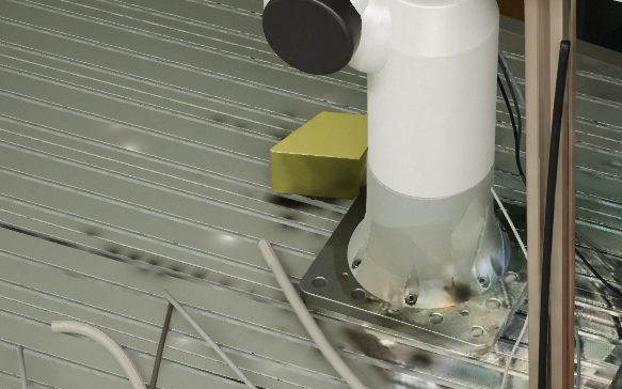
Depth reading at the point at x=138, y=133 in cm?
Answer:
287cm
how about the point at x=363, y=206, is it farther than 100cm from the camera
Answer:
Yes
Using depth, how far is the point at x=306, y=161 from the point at x=447, y=305 in cm?
Answer:
25cm
Compute the norm of the vector from the yellow box near x=298, y=168 to the point at x=284, y=346. In cm, please.
Answer:
24cm
I want to know how far the yellow box near x=298, y=168 is from the camera. In cm, please.
Answer:
276cm
